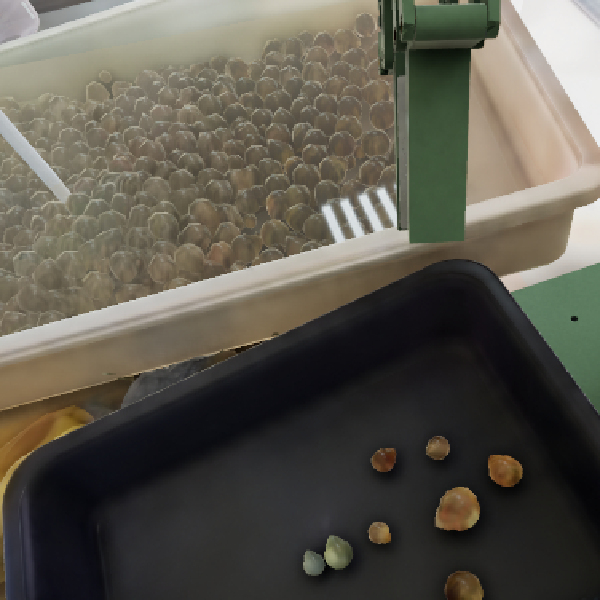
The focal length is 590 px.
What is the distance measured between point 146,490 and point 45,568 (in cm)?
7.8

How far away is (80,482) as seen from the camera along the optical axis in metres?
0.403

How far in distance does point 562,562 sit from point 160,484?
0.269 meters

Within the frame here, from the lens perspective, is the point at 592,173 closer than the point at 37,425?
Yes

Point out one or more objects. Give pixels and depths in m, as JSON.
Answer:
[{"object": "brown snail", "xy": [455, 501], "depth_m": 0.323}]

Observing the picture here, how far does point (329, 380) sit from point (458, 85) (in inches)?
9.14

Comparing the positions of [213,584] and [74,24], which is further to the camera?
[74,24]

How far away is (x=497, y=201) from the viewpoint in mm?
357

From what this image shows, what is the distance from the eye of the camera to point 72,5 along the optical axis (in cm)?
103.3

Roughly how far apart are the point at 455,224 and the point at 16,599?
1.034 feet

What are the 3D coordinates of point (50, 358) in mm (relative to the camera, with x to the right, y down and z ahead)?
(-177, 44, 440)

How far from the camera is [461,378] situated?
1.286 feet

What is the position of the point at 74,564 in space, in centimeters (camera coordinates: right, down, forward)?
(-14.2, 16.9, 37.7)

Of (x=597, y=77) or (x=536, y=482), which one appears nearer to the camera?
(x=536, y=482)

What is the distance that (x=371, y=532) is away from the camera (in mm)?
340

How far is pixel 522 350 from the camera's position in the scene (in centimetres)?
33.5

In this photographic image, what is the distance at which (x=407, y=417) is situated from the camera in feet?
1.273

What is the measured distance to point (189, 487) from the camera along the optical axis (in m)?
0.407
